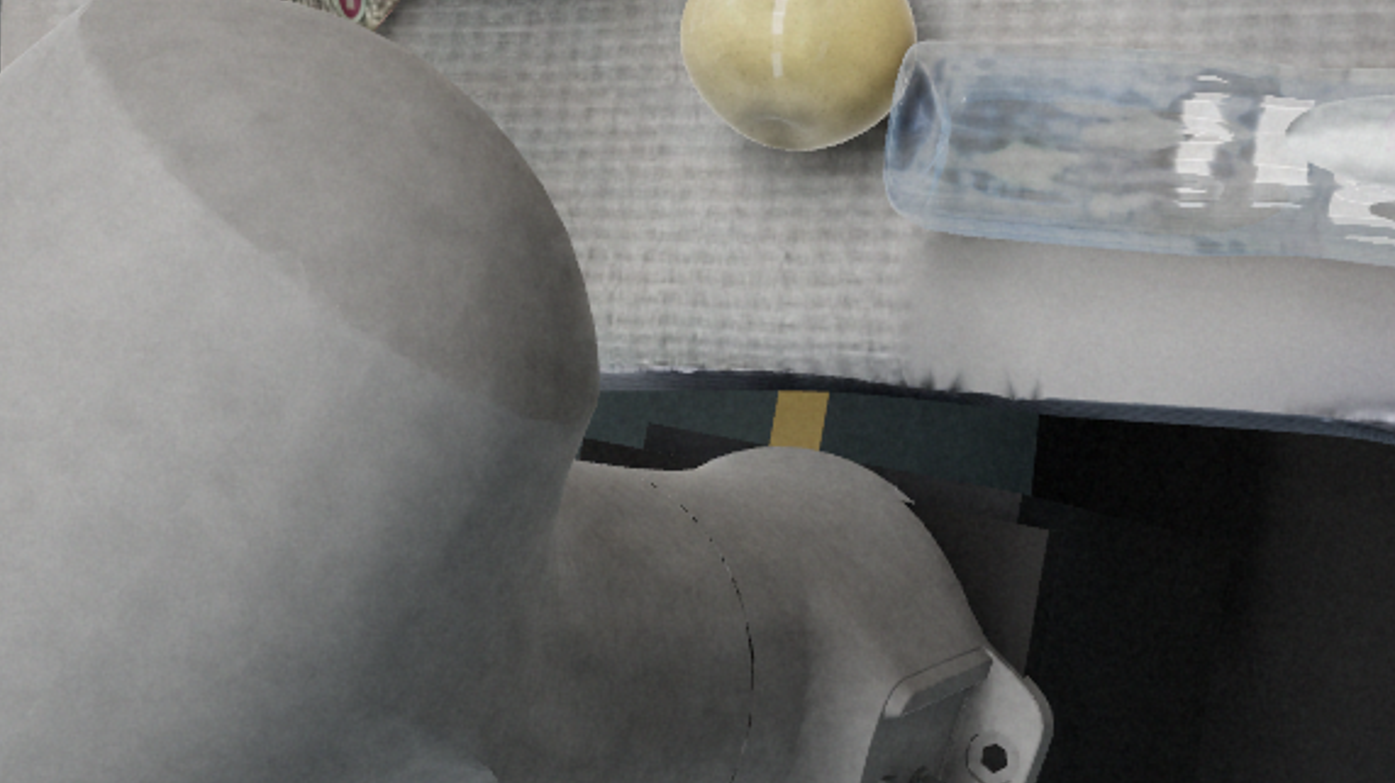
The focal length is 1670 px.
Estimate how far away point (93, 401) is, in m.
0.200
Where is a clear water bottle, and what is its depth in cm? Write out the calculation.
Pixel: (1179, 130)
Edge pixels: (1165, 253), (1178, 51)
Apparent size = √((1178 − 1165)² + (253 − 51)²) = 202 px
Real size ≈ 6.1 cm
Distance from the camera = focal length × real size ÷ apparent size = 1670 × 6.1 ÷ 202 = 50.4 cm
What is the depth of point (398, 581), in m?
0.221
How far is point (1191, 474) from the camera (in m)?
1.068
